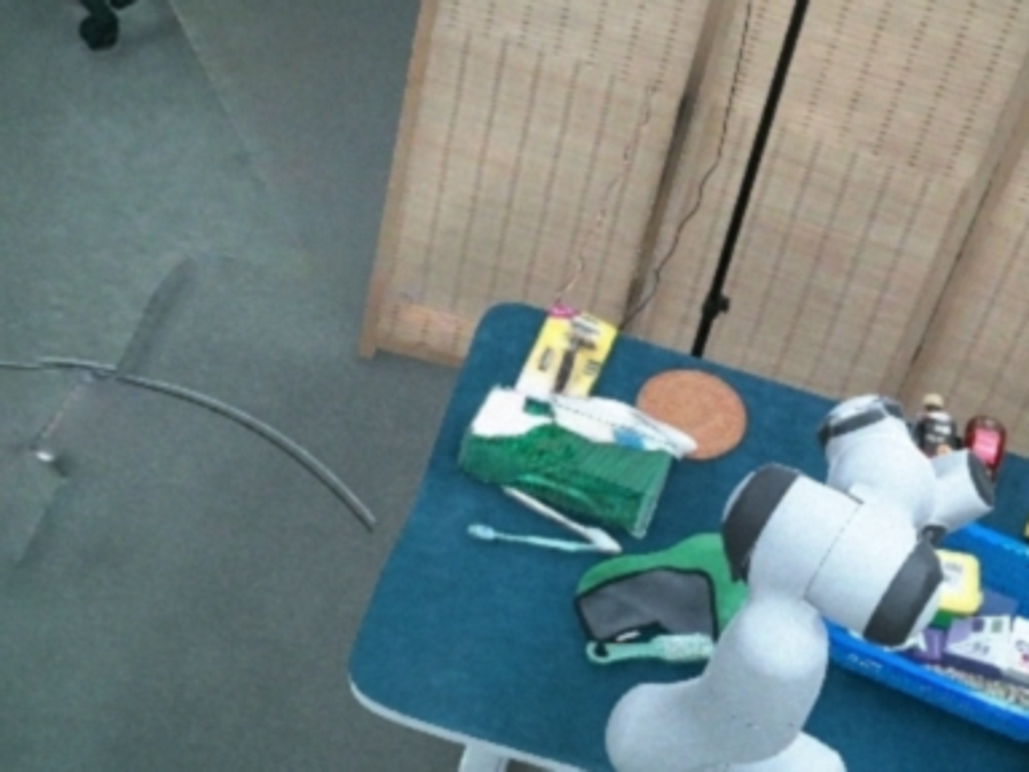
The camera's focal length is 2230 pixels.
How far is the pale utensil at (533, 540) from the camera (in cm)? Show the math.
Actual size ≈ 16.6 cm
Edges: (469, 531), (596, 549)
Size in pixels = sqrt((596 - 469)^2 + (549 - 531)^2) = 128 px
Depth = focal length * actual size / size in pixels = 2230 * 16.6 / 128 = 289.2 cm
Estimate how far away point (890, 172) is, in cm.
350.4
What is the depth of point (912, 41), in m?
3.318
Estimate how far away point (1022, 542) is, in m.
3.055
